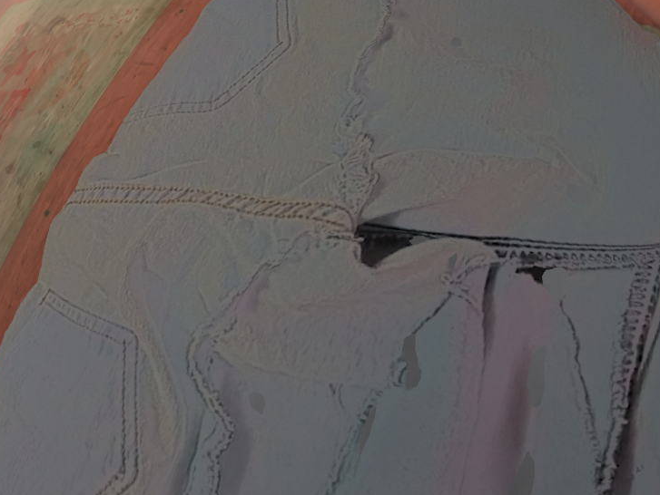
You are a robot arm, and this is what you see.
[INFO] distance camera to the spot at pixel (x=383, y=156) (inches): 10.1
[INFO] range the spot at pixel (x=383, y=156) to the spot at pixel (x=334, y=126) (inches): 1.3
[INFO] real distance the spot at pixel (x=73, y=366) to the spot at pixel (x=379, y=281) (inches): 5.9
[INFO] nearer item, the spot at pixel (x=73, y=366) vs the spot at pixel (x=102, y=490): spot at pixel (x=102, y=490)
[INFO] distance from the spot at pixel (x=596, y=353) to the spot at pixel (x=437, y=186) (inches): 3.7
